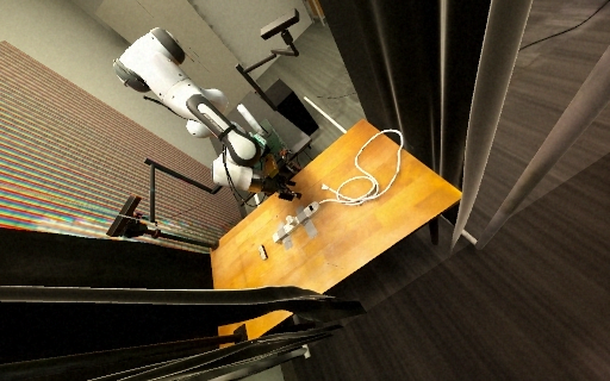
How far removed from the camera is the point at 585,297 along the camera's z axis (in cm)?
90.6

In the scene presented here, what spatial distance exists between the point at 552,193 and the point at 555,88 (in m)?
0.751

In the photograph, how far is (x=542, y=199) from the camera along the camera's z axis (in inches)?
43.72

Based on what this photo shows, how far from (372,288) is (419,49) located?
1.356m

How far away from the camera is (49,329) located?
215 mm

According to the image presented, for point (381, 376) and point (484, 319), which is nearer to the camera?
point (484, 319)

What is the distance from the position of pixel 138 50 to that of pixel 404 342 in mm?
1786

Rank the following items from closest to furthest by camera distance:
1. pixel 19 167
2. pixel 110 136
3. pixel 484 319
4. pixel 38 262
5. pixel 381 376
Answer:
pixel 38 262 → pixel 19 167 → pixel 484 319 → pixel 381 376 → pixel 110 136

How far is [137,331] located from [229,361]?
497 millimetres

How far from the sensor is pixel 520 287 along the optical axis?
102.0 cm

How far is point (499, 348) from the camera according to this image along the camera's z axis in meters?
0.973

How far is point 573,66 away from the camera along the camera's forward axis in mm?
1292

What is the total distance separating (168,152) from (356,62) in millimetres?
1829

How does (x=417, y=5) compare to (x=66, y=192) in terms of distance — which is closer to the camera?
(x=417, y=5)

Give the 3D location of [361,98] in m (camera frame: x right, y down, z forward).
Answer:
(0.268, -0.437, 0.942)

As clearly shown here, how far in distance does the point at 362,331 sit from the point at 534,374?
0.770 meters

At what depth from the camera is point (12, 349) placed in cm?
19.0

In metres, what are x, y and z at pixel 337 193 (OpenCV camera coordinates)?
(0.150, 0.014, 0.912)

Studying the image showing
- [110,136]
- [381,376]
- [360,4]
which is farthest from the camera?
[110,136]

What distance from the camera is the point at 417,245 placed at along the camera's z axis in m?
1.329

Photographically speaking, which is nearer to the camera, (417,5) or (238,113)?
(417,5)

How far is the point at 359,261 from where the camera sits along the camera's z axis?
759 millimetres

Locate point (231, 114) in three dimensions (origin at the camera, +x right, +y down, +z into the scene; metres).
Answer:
(-0.646, -0.667, 1.755)
